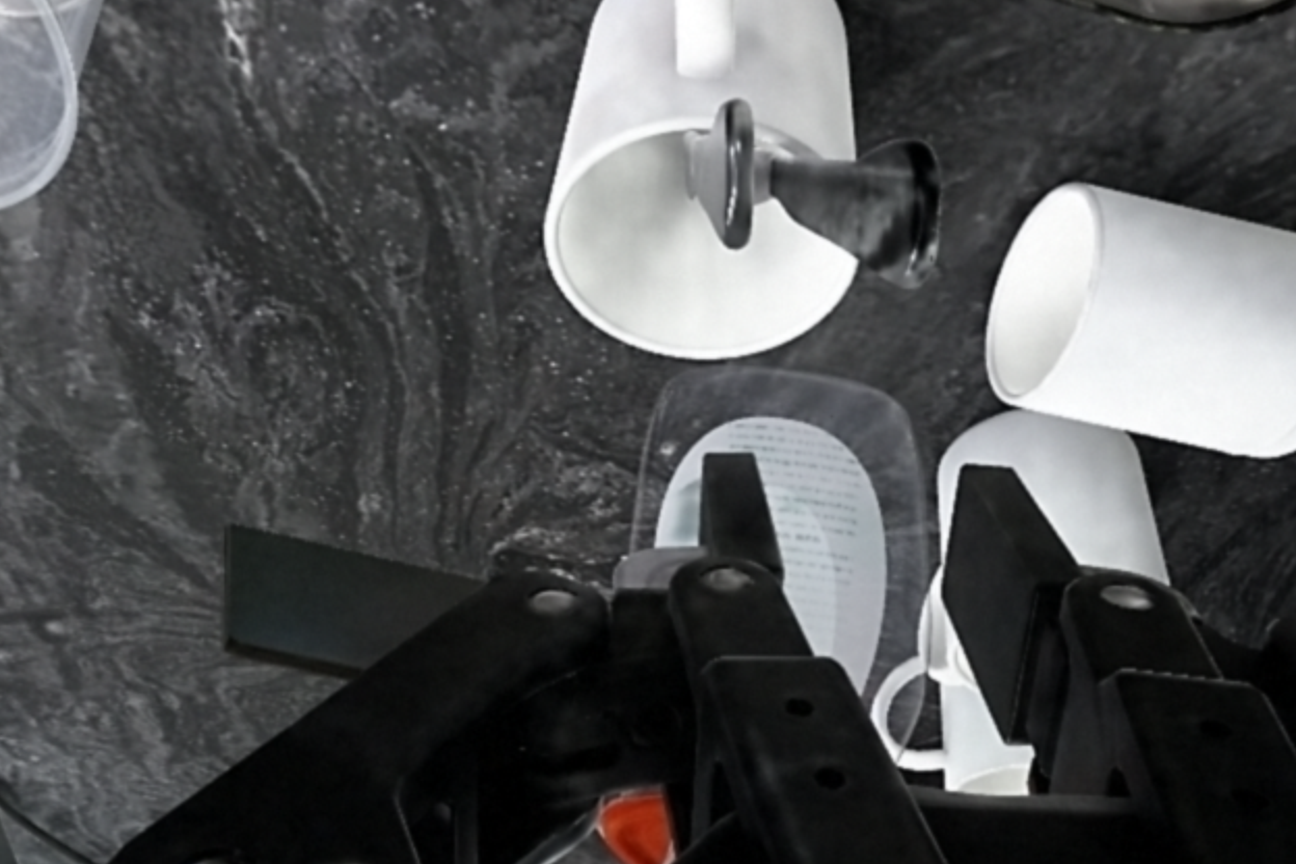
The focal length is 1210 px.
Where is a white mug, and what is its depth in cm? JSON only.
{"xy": [1213, 376], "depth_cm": 34.5}
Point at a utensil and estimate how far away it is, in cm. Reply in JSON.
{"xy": [719, 181], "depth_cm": 17.0}
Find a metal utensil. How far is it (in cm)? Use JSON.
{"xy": [852, 210], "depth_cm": 19.2}
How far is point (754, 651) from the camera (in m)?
0.11
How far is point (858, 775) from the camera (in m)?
0.09
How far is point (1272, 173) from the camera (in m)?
0.37
